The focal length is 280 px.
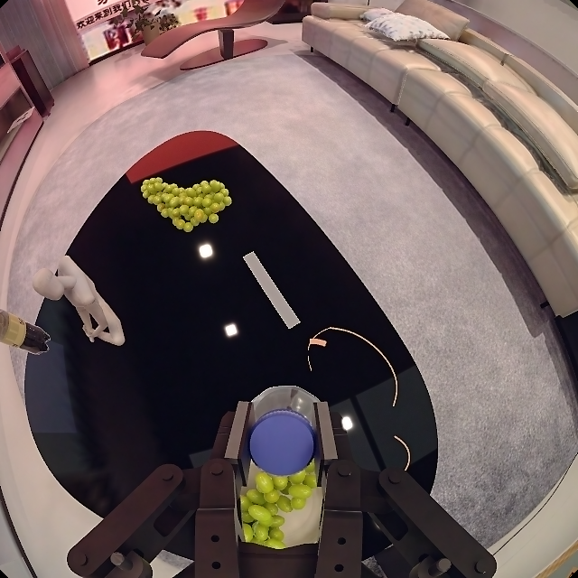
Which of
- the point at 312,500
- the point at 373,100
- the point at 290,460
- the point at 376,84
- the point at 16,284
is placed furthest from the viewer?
the point at 373,100

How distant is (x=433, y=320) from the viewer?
2.844 ft

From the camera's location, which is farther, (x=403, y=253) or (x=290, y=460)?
(x=403, y=253)

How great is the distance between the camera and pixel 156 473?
0.08m

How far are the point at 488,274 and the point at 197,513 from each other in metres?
1.23

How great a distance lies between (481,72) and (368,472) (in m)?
1.80

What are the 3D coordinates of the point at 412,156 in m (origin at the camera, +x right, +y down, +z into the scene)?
(0.623, -0.669, 1.200)

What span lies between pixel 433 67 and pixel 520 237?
1.08 metres

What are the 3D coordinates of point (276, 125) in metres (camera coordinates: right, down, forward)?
(-0.064, -0.862, 1.285)

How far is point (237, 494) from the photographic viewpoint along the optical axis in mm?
88

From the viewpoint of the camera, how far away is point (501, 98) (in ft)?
2.82

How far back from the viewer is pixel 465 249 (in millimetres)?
982

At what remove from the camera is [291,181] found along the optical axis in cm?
110.8

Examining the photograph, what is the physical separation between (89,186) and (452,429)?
6.384ft

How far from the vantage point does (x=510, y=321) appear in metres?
0.86

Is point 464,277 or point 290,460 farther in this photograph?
point 464,277

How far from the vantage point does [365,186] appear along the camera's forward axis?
1102 millimetres
